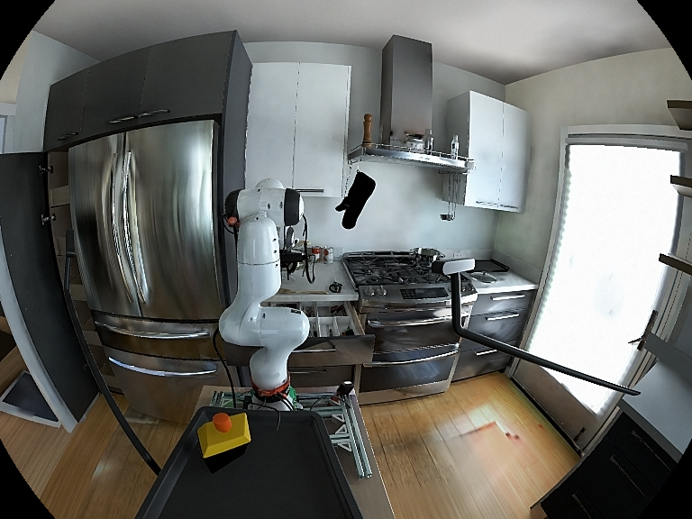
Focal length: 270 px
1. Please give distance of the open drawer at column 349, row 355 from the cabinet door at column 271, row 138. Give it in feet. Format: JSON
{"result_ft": 4}
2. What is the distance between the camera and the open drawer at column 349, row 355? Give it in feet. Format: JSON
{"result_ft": 4}
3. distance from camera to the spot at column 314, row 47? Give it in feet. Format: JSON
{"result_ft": 5}
